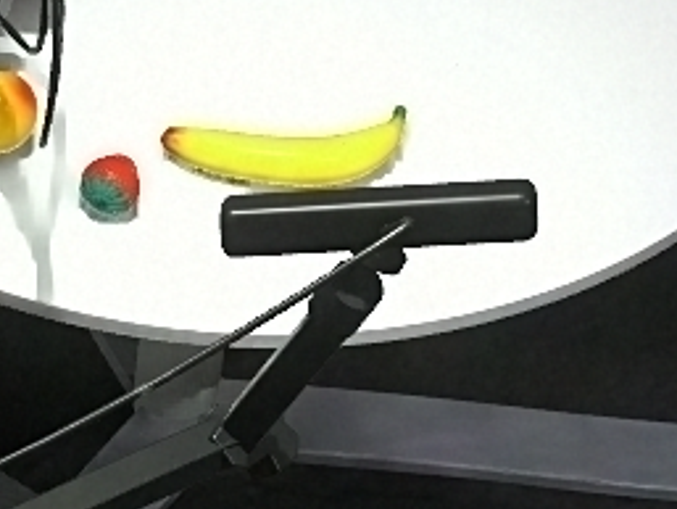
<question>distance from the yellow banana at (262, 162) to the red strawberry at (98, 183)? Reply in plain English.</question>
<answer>The distance separating the yellow banana at (262, 162) and the red strawberry at (98, 183) is roughly 12 centimetres.</answer>
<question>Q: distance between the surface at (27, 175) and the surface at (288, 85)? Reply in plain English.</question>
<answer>The surface at (288, 85) lies at a distance from the surface at (27, 175) of about 22 centimetres.</answer>
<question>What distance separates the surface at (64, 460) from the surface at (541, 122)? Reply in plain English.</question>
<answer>The distance of the surface at (64, 460) from the surface at (541, 122) is about 85 centimetres.</answer>
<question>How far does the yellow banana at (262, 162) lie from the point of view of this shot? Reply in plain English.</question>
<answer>The range from the camera to the yellow banana at (262, 162) is 309 centimetres.</answer>
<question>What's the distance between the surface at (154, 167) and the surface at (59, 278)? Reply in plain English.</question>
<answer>Measured in 3D, the distance from the surface at (154, 167) to the surface at (59, 278) is 13 centimetres.</answer>
